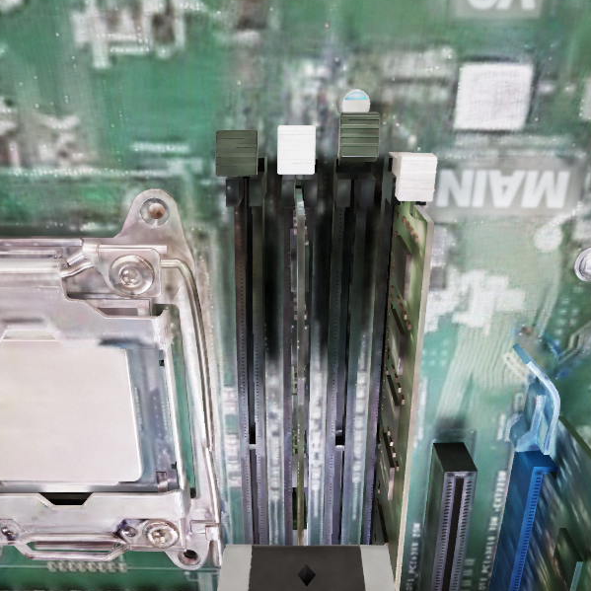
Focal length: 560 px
> distance camera the green ram module at [404, 279]
(a) 7 inches
(b) 4 inches
b
> In this image, which is closer: pixel [587, 523] or pixel [356, 540]?
(a) pixel [356, 540]
(b) pixel [587, 523]
b
> i need the depth for pixel [519, 545]
(a) 3 inches
(b) 5 inches
b
